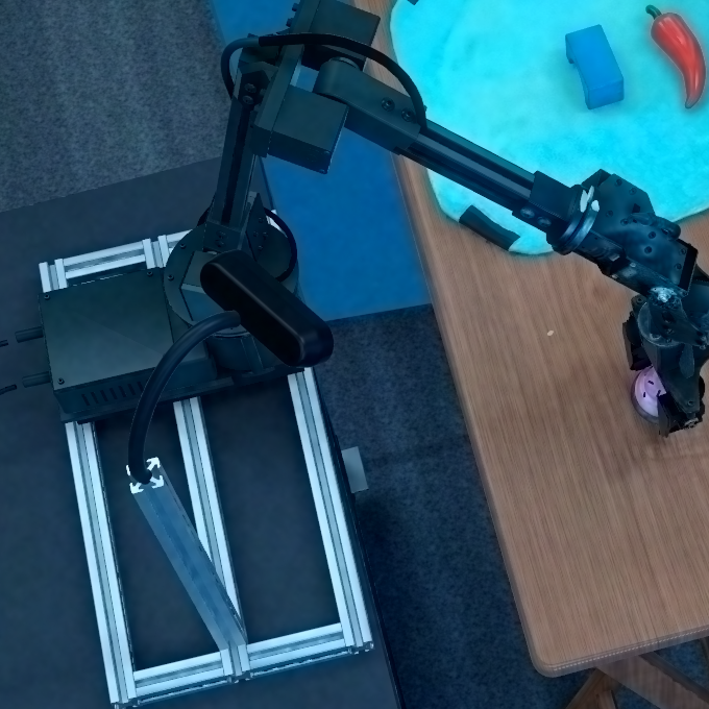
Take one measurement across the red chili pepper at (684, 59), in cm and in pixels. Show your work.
Actual size ≈ 7.4 cm
Opposite edges: (662, 13), (701, 94)
Apparent size = √((701 − 662)² + (94 − 13)²) = 90 px
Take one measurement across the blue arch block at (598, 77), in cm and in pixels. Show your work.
Actual size ≈ 6.3 cm
Opposite edges: (579, 30), (610, 104)
Apparent size = √((610 − 579)² + (104 − 30)²) = 80 px
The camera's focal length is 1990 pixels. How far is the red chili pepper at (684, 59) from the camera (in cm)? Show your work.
Depth = focal length × actual size ÷ apparent size = 1990 × 7.4 ÷ 90 = 163.6 cm
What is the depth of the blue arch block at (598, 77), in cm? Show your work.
Depth = focal length × actual size ÷ apparent size = 1990 × 6.3 ÷ 80 = 156.7 cm
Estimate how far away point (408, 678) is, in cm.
215.0
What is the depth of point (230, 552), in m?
1.50
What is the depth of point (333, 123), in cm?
118.6
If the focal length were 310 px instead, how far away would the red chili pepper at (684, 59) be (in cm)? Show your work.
Depth = focal length × actual size ÷ apparent size = 310 × 7.4 ÷ 90 = 25.5 cm
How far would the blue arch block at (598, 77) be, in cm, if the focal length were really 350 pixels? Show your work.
Depth = focal length × actual size ÷ apparent size = 350 × 6.3 ÷ 80 = 27.6 cm
